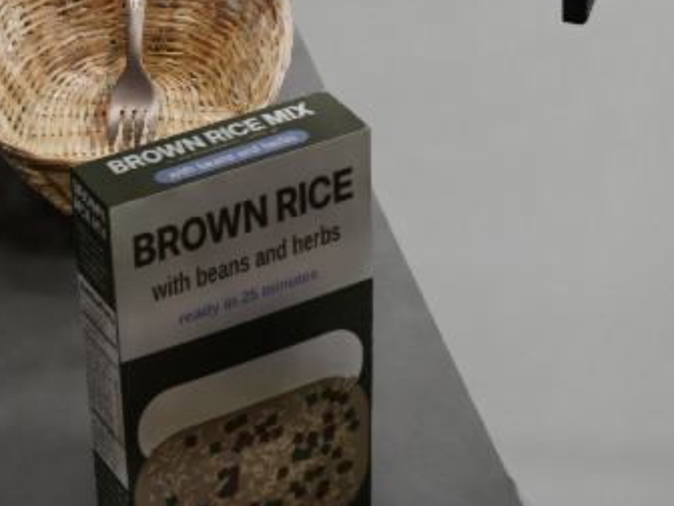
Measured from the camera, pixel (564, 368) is 245.8 centimetres away.
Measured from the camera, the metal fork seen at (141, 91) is 118.3 centimetres away.
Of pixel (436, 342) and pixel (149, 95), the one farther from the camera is pixel (149, 95).
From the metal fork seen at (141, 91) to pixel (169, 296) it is 37.1 centimetres.
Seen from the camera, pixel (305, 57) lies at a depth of 124.0 centimetres.
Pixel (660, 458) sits 233.2 centimetres from the camera.
